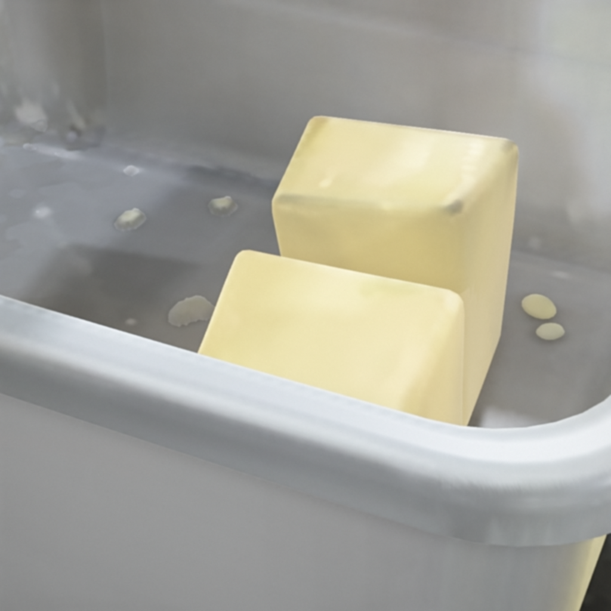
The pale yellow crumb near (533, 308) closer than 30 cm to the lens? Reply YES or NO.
NO
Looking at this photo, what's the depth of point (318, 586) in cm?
24.8 cm
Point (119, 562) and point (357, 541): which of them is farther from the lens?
point (119, 562)
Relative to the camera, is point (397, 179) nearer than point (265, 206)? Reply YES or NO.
YES
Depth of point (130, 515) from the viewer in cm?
26.2 cm
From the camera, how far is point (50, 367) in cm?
22.6 cm
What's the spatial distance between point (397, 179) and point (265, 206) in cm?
16.4 cm
